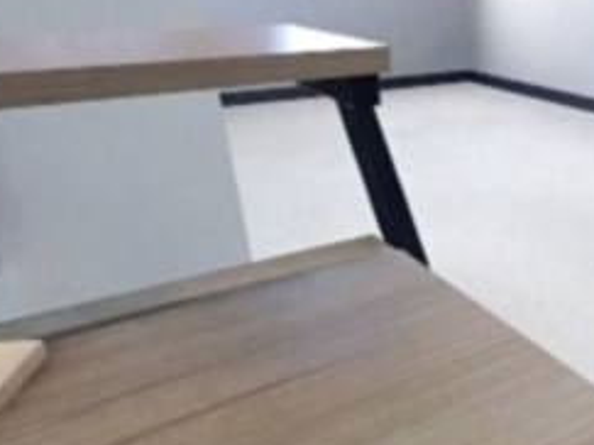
Q1. Please report how much more distance separates the camera from the point at column 365, row 150 than from the point at column 135, row 424. Measure in mm.
A1. The gap is 162 millimetres.

Q2. Please report how much more distance separates the camera from the point at column 8, row 365 than from the point at column 561, row 389. Measure in mm.
A2. The gap is 78 millimetres.

Q3. Would you say the point at column 147, row 382 sits under 100 millimetres away from the camera?
A3. No

